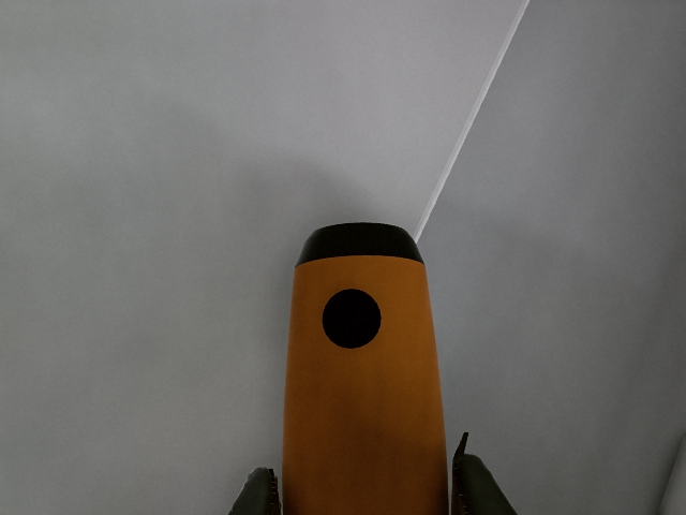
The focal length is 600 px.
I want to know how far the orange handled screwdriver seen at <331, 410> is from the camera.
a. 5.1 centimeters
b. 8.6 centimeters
b.

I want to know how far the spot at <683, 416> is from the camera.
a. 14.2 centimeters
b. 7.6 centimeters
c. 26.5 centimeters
c.

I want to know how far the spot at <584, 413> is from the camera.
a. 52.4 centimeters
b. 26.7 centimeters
b.

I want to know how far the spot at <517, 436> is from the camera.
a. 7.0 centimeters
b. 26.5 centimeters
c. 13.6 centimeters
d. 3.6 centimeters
b.

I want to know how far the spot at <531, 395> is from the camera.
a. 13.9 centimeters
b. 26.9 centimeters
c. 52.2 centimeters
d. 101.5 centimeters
b.

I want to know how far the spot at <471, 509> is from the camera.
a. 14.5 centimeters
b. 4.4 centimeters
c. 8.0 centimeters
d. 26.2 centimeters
c.

